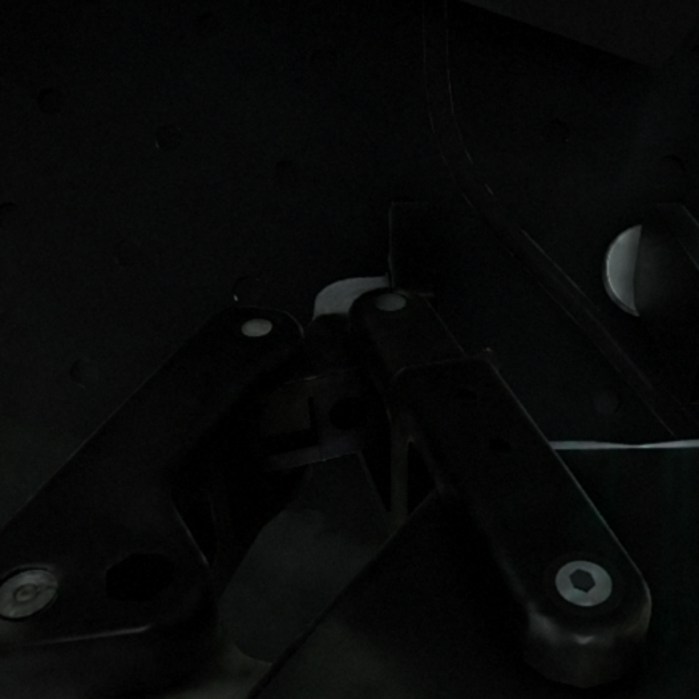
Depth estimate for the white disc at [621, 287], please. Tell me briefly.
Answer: The range from the camera to the white disc at [621, 287] is 164 millimetres.
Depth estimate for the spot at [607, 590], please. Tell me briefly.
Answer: The range from the camera to the spot at [607, 590] is 68 millimetres.
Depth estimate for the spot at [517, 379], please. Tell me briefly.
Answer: The range from the camera to the spot at [517, 379] is 167 millimetres.
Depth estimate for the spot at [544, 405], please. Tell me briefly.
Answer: The range from the camera to the spot at [544, 405] is 166 millimetres.
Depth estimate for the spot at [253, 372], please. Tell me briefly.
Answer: The range from the camera to the spot at [253, 372] is 106 millimetres.
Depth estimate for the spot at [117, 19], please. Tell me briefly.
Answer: The range from the camera to the spot at [117, 19] is 179 millimetres.
